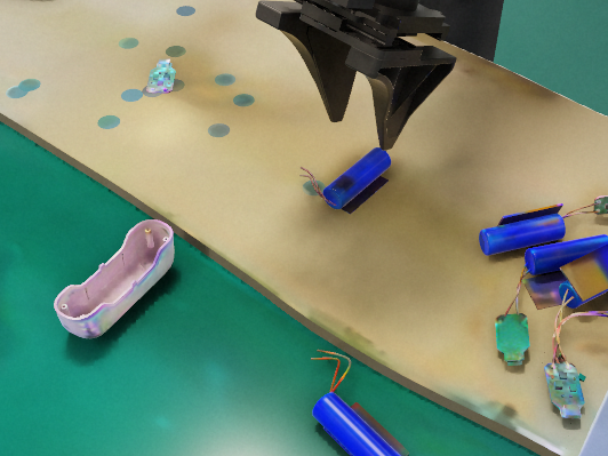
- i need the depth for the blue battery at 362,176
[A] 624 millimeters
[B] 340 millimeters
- A
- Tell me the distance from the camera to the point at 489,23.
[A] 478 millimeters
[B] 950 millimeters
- B
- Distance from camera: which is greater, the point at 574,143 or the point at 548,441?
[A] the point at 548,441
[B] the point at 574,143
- B
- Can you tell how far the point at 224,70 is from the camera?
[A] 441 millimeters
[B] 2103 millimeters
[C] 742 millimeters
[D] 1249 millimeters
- C
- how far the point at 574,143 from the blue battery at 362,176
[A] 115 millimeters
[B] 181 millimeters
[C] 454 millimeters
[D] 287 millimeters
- B
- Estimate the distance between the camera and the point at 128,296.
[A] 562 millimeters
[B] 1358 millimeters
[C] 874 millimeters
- A
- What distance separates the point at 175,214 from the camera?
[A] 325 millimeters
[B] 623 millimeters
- B
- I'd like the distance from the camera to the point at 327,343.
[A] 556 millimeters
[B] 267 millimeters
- A
